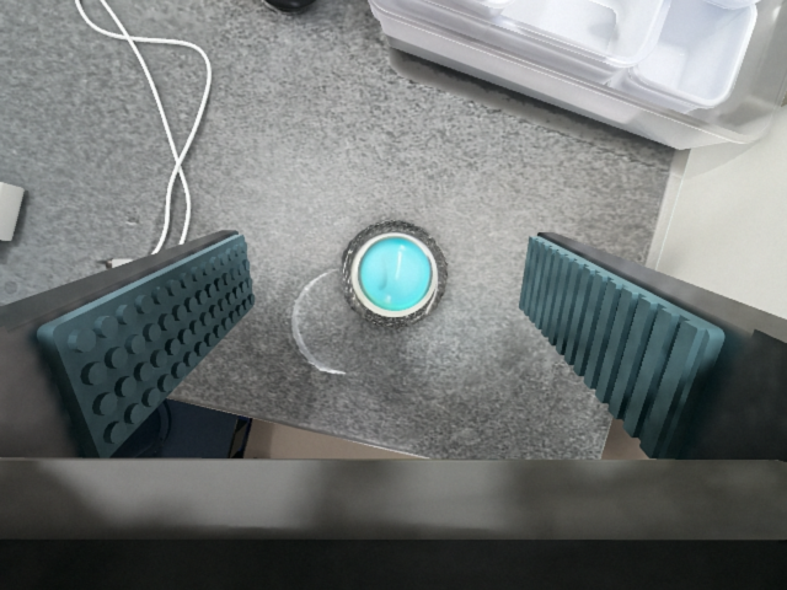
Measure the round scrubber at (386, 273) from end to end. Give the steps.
True size ≈ 8.8 cm
Endpoints: (339, 271), (447, 277)
Size in pixels = √((447 − 339)² + (277 − 271)²) = 108 px
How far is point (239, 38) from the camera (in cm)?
28.3
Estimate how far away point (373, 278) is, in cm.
24.3
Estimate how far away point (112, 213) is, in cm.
28.6
